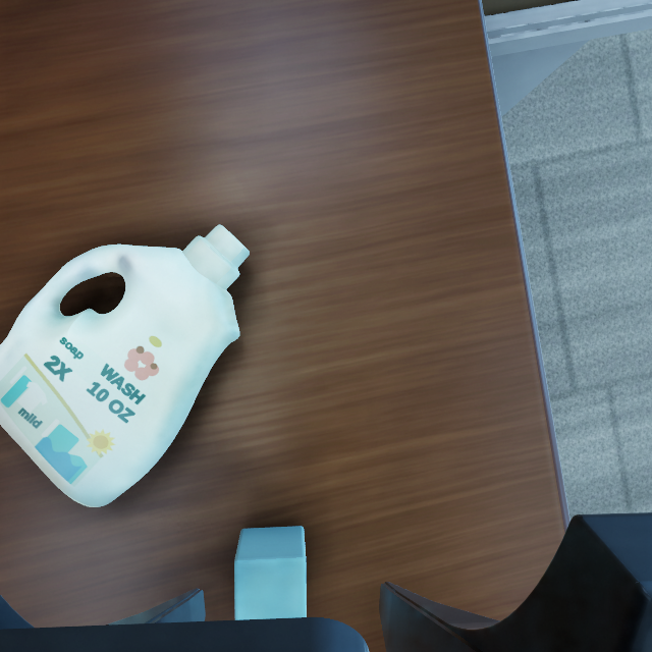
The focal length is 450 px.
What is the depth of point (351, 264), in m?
0.17
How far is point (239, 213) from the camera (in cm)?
16.7
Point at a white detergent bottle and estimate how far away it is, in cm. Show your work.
Position in the image: (78, 431)
Edges: (37, 465), (181, 249)
Size in pixels = sqrt((181 - 37)^2 + (465 - 249)^2) = 260 px
True size ≈ 7.8 cm
Distance = focal length * true size / size in pixels = 450 * 7.8 / 260 = 13.5 cm
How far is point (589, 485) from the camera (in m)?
1.00
